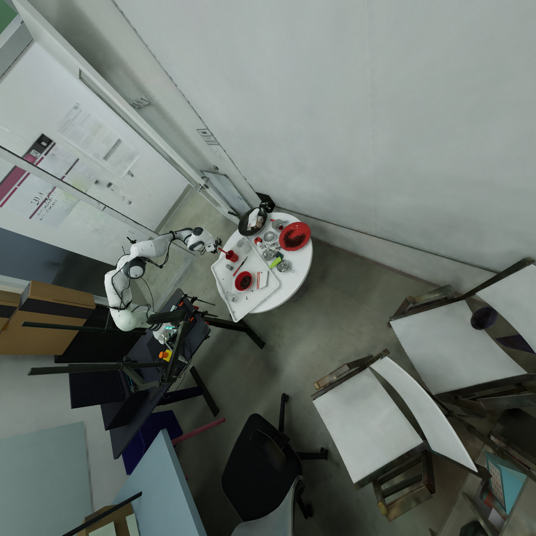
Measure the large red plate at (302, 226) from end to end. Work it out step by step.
True size ≈ 25.7 cm
Edge pixels: (282, 248), (306, 224)
Apparent size = √((306 − 282)² + (248 − 224)²) = 34 px
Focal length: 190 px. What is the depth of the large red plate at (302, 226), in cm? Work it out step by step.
Distance from the camera = focal length × true size / apparent size = 190 × 25.7 / 34 = 143.6 cm
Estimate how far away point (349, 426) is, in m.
1.132
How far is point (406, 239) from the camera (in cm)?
115.9
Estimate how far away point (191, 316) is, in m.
1.366
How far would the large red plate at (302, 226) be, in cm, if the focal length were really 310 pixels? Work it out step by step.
Distance from the camera = focal length × true size / apparent size = 310 × 25.7 / 34 = 234.3 cm
